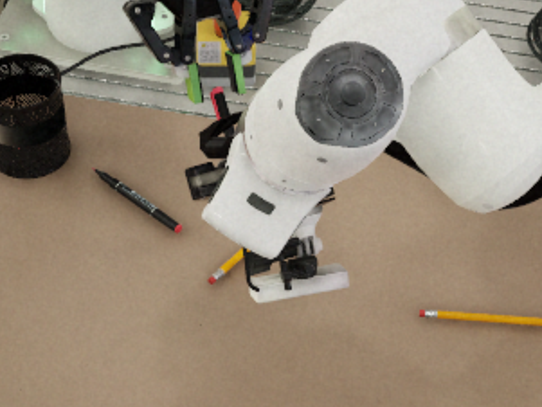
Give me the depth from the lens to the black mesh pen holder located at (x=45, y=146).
Roughly 1.29 meters.
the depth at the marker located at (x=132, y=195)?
Roughly 1.28 meters.
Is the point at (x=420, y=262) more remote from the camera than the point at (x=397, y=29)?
Yes.
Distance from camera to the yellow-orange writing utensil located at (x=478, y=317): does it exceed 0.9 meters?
Yes.
